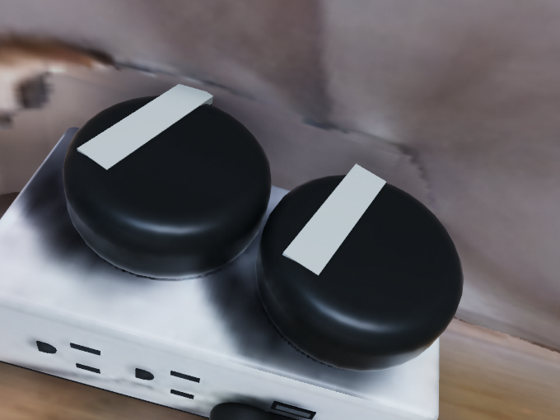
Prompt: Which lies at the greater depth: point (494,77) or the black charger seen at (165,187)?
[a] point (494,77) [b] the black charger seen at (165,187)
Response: [b]

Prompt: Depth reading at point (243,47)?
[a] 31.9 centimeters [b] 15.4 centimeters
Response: [b]

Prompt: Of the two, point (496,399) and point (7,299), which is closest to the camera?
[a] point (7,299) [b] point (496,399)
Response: [a]

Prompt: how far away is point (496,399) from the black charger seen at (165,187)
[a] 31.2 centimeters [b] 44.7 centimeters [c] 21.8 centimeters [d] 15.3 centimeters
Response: [d]

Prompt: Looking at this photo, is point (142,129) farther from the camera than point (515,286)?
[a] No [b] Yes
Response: [a]

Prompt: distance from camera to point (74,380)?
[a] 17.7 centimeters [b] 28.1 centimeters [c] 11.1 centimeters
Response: [a]

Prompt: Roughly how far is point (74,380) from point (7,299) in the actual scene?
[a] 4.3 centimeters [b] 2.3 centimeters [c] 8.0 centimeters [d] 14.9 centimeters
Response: [a]

